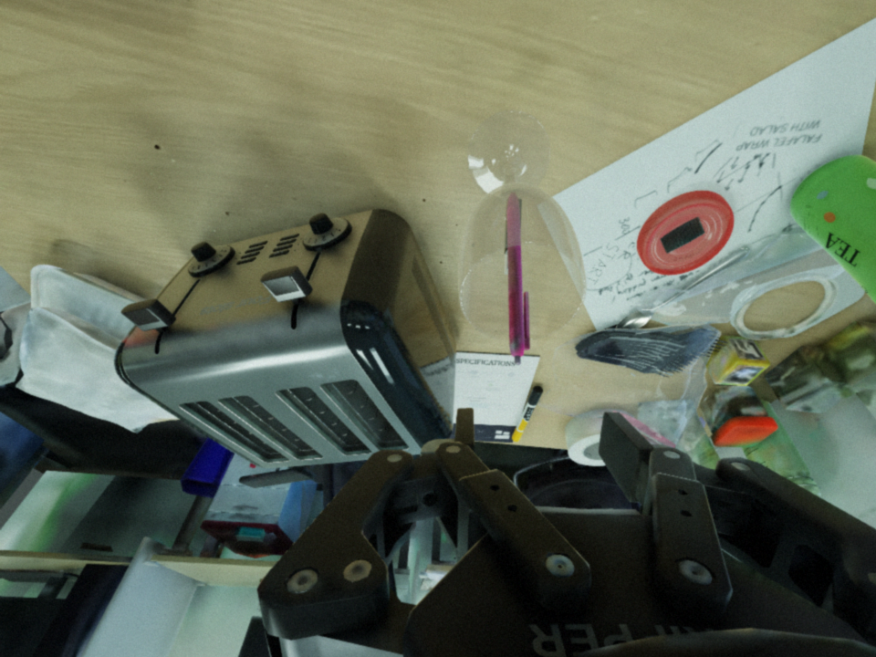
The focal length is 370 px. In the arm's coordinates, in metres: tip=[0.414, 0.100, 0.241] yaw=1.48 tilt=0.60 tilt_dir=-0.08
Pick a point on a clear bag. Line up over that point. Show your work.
Clear bag: pixel (794, 254)
Going straight down, the gripper lands at: (515, 239)
Error right in the image ≈ 0.332 m
Error up in the image ≈ -0.085 m
Image right, in the arm's axes = (cos(yaw), sin(yaw)) = (cos(1.48), sin(1.48)) = (0.091, 0.996)
Image up, in the arm's axes = (-sin(yaw), cos(yaw)) = (-0.996, 0.091)
Move = error right · image right + error up · image up = 0.332 · (0.091, 0.996) + (-0.085) · (-0.996, 0.091) = (0.115, 0.323) m
Goal = tip + move = (0.414, 0.100) + (0.115, 0.323) = (0.529, 0.423) m
Length of the move = √(0.115² + 0.323²) = 0.343 m
Lined up already (within 0.02 m)? 0.343 ≥ 0.02, so no
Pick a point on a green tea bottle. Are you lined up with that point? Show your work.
Green tea bottle: pixel (868, 227)
Going straight down, the gripper lands at: (515, 239)
Error right in the image ≈ 0.294 m
Error up in the image ≈ -0.007 m (measured in the arm's xy plane; from this camera angle, the point appears above the landing spot)
Image right, in the arm's axes = (cos(yaw), sin(yaw)) = (cos(1.48), sin(1.48)) = (0.091, 0.996)
Image up, in the arm's axes = (-sin(yaw), cos(yaw)) = (-0.996, 0.091)
Move = error right · image right + error up · image up = 0.294 · (0.091, 0.996) + (-0.007) · (-0.996, 0.091) = (0.034, 0.292) m
Goal = tip + move = (0.414, 0.100) + (0.034, 0.292) = (0.448, 0.392) m
Length of the move = √(0.034² + 0.292²) = 0.294 m
Lined up (within 0.02 m)? 0.294 ≥ 0.02, so no
